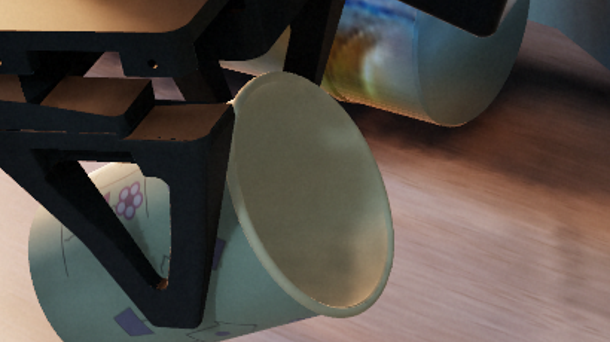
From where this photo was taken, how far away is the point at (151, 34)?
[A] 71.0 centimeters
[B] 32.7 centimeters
[A]
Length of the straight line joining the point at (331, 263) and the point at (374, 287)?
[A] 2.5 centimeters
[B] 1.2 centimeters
[A]
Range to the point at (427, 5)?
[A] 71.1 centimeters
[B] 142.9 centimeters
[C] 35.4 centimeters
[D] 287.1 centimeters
[A]
